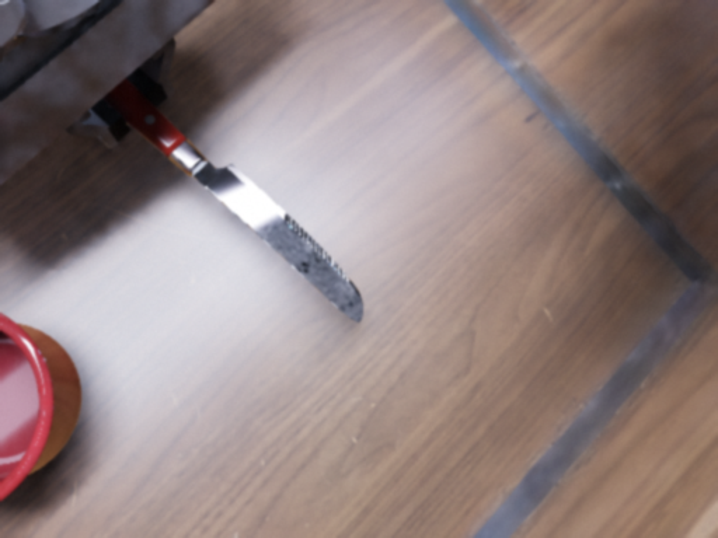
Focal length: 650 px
### When you look at this picture and think about how far things are from the camera, which would you say is nearer, the knife @ <142, 108> or point <683, 3>?
knife @ <142, 108>

### From the camera's point of view, which is nearer: point <118, 338> or point <556, 245>?
point <118, 338>

### Let me know the depth of point <655, 268>. Measure in mm.
420

### Give me the range from the camera to point <373, 516>. Measure in mm.
366

### Please tell me the depth of point <333, 519> as seen from the camera. Measure in mm.
361

### Check whether the distance from the camera to point <633, 289> exceeds 910 millimeters.
no

